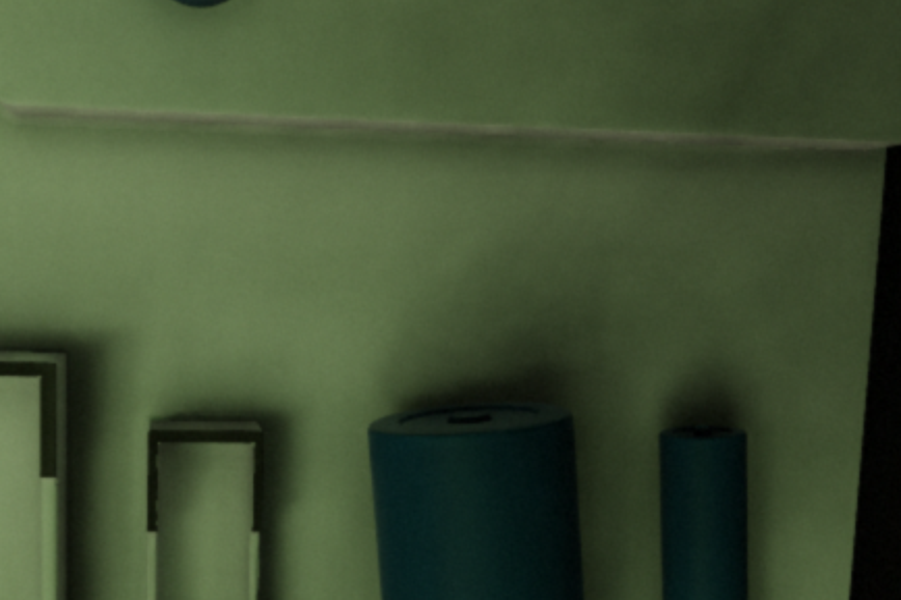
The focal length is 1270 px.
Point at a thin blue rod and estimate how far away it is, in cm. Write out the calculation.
Position in the image: (696, 540)
Endpoints: (662, 572), (747, 571)
Span in the image = √((747 − 662)² + (572 − 571)²) = 85 px
True span ≈ 1.4 cm
Depth = focal length × true span ÷ span in the image = 1270 × 1.4 ÷ 85 = 20.9 cm
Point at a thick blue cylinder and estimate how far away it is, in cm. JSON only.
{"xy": [457, 571], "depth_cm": 19.2}
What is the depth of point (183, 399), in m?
0.215
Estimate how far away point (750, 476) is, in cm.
22.9
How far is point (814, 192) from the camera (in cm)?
22.4
